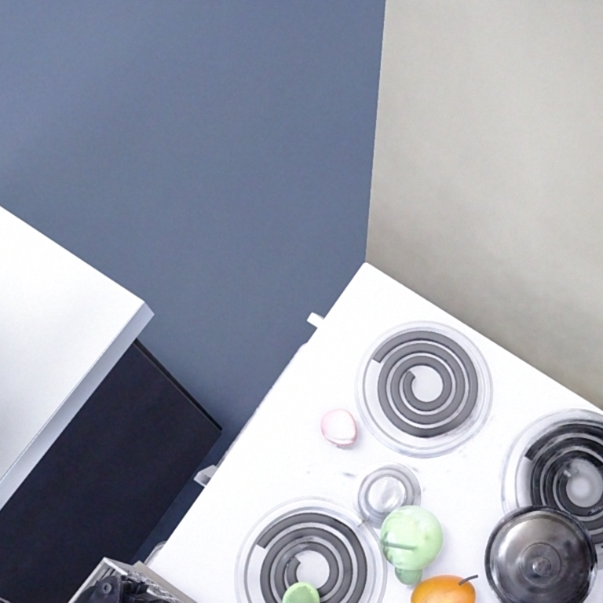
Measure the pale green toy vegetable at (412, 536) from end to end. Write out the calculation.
Actual size ≈ 5.4 cm
Opposite edges: (391, 564), (431, 512)
Size in the image = √((431 - 391)² + (564 - 512)²) = 66 px
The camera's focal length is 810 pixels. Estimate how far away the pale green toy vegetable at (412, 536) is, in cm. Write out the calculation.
Distance = focal length · actual size / size in the image = 810 · 5.4 / 66 = 66.3 cm
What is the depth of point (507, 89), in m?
0.417
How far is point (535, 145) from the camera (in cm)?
44.7
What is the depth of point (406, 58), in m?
0.447
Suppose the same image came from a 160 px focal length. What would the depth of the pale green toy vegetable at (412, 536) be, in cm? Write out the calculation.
Distance = focal length · actual size / size in the image = 160 · 5.4 / 66 = 13.1 cm
